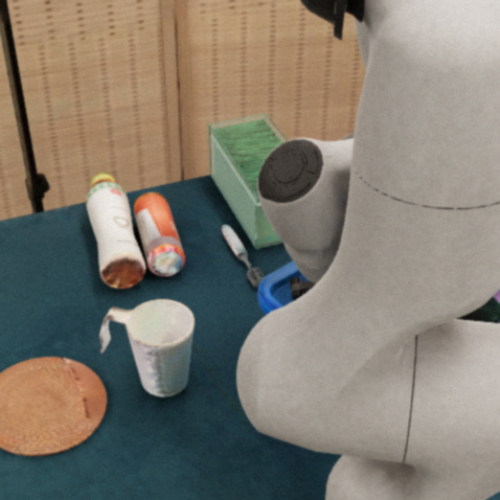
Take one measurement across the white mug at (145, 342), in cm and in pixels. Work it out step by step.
True size ≈ 9.6 cm
Opposite edges: (141, 379), (150, 301)
Size in the image = √((150 − 141)² + (379 − 301)²) = 79 px
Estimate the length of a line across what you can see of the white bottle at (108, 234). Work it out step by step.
True size ≈ 5.4 cm
Opposite edges: (95, 237), (132, 229)
Size in the image = √((132 − 95)² + (237 − 229)²) = 38 px
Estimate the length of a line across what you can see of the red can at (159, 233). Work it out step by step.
True size ≈ 5.1 cm
Opposite edges: (141, 239), (175, 229)
Size in the image = √((175 − 141)² + (239 − 229)²) = 35 px
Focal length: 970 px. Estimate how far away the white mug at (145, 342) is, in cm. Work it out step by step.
Distance = focal length × true size / size in the image = 970 × 9.6 / 79 = 117.9 cm
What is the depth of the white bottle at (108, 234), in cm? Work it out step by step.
Distance = focal length × true size / size in the image = 970 × 5.4 / 38 = 137.8 cm
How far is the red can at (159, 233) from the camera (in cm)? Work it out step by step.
Distance = focal length × true size / size in the image = 970 × 5.1 / 35 = 141.3 cm
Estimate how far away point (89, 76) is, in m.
1.954
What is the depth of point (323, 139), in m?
2.180
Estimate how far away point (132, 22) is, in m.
1.911
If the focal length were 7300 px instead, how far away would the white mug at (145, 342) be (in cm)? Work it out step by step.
Distance = focal length × true size / size in the image = 7300 × 9.6 / 79 = 887.1 cm
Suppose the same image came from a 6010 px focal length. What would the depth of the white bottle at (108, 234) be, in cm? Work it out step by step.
Distance = focal length × true size / size in the image = 6010 × 5.4 / 38 = 854.1 cm
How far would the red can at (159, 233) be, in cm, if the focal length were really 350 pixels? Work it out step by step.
Distance = focal length × true size / size in the image = 350 × 5.1 / 35 = 51.0 cm
